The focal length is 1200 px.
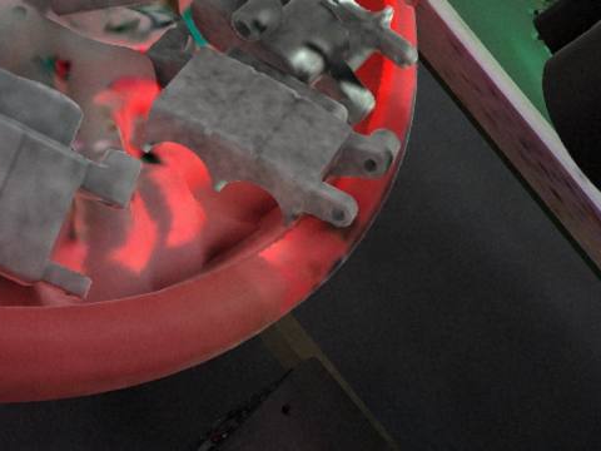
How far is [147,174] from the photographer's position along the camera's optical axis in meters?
0.46

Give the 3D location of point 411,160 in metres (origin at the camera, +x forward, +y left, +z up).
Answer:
(1.824, -0.168, 0.098)

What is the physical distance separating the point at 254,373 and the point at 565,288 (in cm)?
67.1

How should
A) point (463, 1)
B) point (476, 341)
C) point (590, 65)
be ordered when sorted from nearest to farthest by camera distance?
1. point (590, 65)
2. point (463, 1)
3. point (476, 341)

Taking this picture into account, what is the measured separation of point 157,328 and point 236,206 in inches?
4.55

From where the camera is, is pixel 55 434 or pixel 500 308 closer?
pixel 55 434

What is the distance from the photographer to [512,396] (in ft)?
5.56

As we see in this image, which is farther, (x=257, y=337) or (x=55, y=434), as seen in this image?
(x=257, y=337)

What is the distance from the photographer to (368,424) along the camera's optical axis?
3.033 feet

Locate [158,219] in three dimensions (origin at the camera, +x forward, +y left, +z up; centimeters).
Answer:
(44.5, 5.3, 0.2)

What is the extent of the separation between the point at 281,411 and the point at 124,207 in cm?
50.1

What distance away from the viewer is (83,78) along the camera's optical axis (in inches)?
18.51

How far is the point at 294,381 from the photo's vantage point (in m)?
0.90

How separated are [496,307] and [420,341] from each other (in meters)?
0.19

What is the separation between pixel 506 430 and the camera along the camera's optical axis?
1.65 metres

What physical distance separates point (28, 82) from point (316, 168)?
10.7 cm

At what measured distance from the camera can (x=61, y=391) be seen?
0.36 m

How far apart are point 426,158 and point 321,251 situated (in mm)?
1422

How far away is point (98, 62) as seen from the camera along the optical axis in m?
0.47

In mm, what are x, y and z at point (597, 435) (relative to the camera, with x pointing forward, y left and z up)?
(1766, -436, -308)

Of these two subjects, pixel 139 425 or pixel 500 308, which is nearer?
pixel 139 425

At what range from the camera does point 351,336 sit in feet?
5.12

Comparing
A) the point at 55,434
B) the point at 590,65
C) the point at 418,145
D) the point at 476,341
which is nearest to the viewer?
the point at 590,65
